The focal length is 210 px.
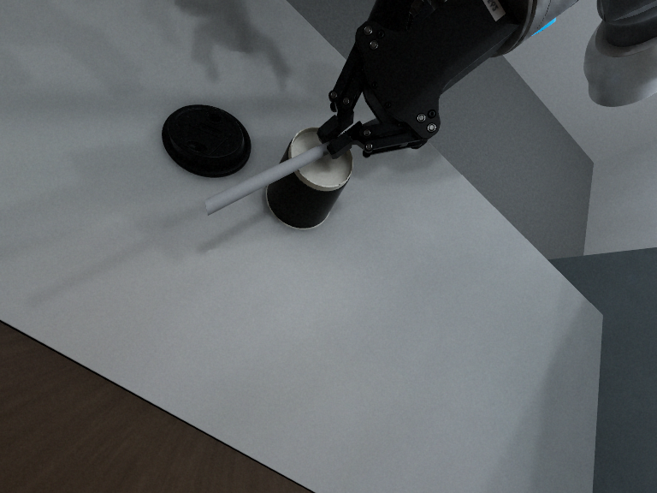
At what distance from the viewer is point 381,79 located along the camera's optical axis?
15.1 centimetres

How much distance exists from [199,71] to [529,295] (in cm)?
62.7

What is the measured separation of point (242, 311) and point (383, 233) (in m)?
0.210

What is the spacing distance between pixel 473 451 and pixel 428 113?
0.415 metres

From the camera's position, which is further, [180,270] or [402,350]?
[402,350]

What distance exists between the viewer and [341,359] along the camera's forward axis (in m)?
0.251

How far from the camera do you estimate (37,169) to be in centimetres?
19.0

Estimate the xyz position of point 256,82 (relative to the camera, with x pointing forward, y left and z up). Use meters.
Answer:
(0.286, 0.097, 0.219)

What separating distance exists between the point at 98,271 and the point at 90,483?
0.152 m

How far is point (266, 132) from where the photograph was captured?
10.88 inches

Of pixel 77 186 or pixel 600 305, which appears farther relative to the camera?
pixel 600 305

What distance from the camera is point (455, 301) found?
33.1 cm

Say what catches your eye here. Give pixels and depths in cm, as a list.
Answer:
- black cup lid (189, 131): 22.2 cm
- white straw (253, 186): 14.5 cm

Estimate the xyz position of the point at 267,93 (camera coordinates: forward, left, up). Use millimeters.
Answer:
(288, 83, 206)

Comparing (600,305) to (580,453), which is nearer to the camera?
(580,453)

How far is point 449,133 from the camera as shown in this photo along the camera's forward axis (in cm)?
162.5

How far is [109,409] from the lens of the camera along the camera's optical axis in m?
0.158

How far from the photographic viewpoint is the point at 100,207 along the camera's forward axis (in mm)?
201
